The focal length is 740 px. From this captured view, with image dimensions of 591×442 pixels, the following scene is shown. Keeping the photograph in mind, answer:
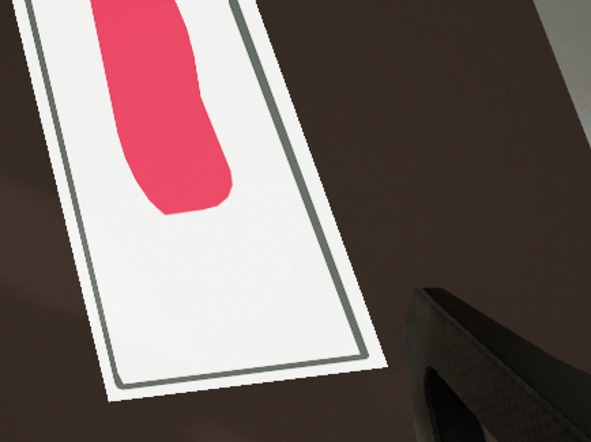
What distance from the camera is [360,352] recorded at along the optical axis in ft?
0.470

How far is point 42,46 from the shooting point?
12.1 cm

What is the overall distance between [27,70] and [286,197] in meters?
0.050

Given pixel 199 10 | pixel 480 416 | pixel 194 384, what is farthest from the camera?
pixel 194 384

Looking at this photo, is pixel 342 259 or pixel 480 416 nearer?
pixel 480 416

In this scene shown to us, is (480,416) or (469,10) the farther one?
(469,10)

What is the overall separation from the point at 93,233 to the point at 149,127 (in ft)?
0.072

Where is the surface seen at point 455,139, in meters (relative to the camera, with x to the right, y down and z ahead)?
(0.028, -0.014, 0.136)

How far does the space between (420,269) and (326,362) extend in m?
0.025

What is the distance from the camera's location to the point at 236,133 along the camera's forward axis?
5.07 inches

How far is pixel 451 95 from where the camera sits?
0.438 feet

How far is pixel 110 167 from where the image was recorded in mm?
128

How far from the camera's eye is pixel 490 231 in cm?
14.2

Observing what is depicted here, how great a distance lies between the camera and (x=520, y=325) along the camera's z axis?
0.486 ft

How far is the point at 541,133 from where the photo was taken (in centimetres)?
13.7

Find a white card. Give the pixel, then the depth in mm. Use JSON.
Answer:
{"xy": [209, 223], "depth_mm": 133}

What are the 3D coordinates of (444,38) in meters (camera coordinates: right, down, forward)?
(0.025, -0.031, 0.131)
